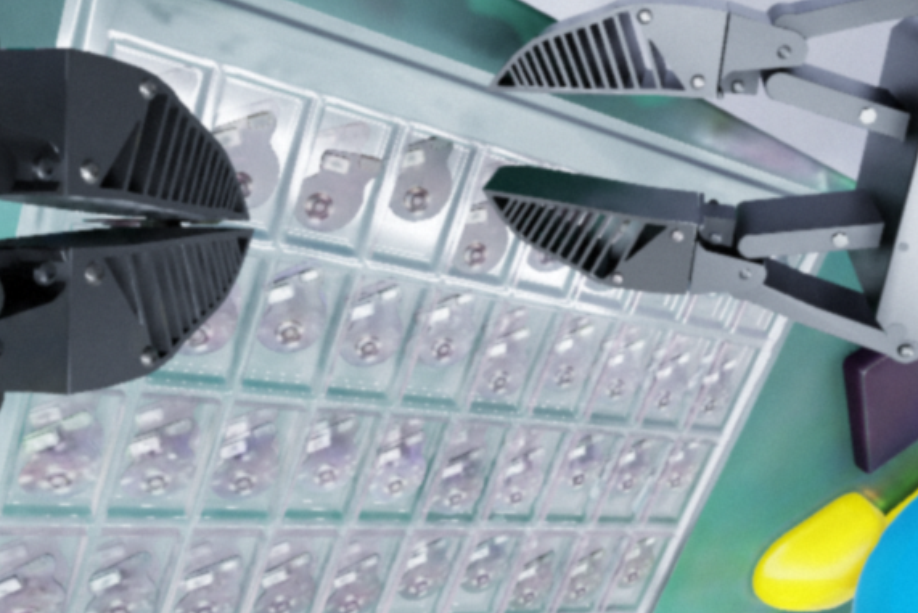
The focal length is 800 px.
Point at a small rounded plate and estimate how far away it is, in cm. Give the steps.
Location: (320, 203)
Opposite edges: (312, 230), (354, 153)
Span in pixels = √((354 − 312)² + (230 − 153)²) = 88 px
Actual span ≈ 2.6 cm
Distance from the camera = focal length × actual span ÷ span in pixels = 800 × 2.6 ÷ 88 = 23.6 cm
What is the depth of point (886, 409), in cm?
39.6
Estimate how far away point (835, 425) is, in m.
0.401
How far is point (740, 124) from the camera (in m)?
0.301
